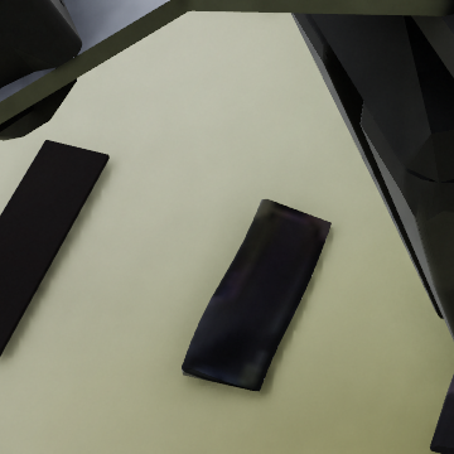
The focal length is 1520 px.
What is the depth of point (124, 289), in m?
0.306
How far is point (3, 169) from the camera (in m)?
0.327
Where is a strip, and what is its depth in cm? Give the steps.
Location: (247, 304)
Edge pixels: (220, 282), (293, 315)
Apparent size = sqrt((293 - 220)**2 + (315 - 282)**2) = 80 px
True size ~ 1.6 cm
Distance from the camera = focal length * true size / apparent size = 1520 * 1.6 / 80 = 30.4 cm
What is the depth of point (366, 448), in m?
0.282
